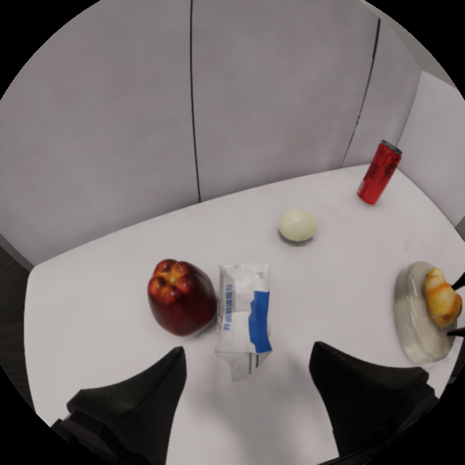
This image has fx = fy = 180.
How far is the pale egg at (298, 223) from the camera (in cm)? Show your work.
Actual size ≈ 4.6 cm
Endpoints: (298, 208), (298, 241)
Size in pixels = 241 - 208 = 33 px
Distance = focal length · actual size / size in pixels = 180 · 4.6 / 33 = 25.1 cm
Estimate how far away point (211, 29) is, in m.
0.120
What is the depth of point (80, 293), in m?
0.201
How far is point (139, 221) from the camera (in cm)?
29.2
